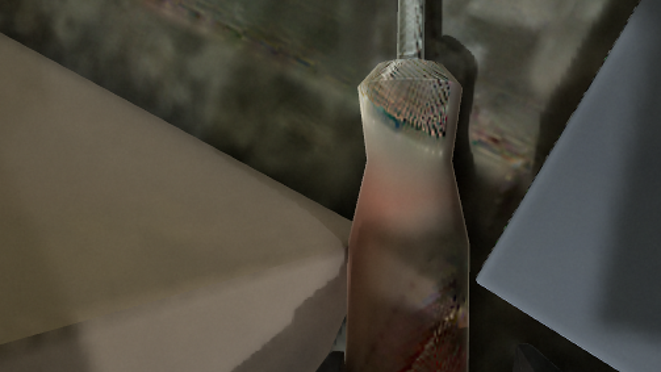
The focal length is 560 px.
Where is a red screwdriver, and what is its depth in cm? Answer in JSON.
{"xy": [400, 263], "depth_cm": 10.6}
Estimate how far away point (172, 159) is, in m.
0.119
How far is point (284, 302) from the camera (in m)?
0.098
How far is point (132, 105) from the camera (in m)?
0.150
